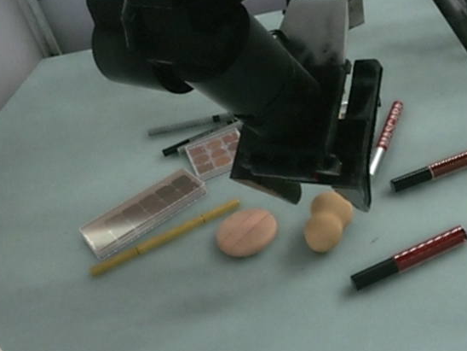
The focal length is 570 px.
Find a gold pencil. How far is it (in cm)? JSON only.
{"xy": [148, 243], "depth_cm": 54.4}
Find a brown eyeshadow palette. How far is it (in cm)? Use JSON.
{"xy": [152, 205], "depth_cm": 58.5}
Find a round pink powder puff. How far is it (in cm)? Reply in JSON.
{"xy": [251, 237], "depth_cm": 51.8}
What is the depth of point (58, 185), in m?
0.676
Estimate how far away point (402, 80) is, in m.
0.722
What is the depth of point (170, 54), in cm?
33.7
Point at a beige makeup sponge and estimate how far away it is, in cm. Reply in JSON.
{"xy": [324, 238], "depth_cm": 48.1}
